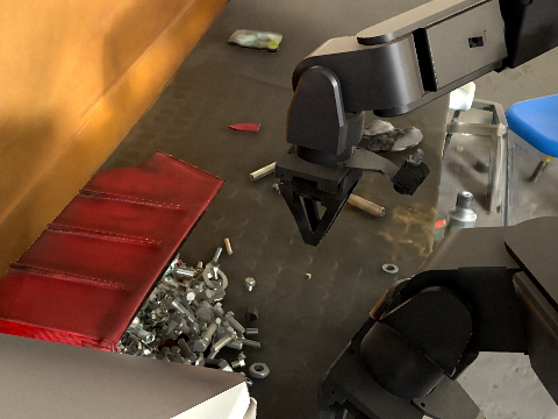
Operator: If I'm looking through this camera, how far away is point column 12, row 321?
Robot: 0.730 m or so.
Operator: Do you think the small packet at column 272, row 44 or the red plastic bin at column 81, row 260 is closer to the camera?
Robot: The red plastic bin, it seems.
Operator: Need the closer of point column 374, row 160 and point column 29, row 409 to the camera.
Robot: I'd say point column 29, row 409.
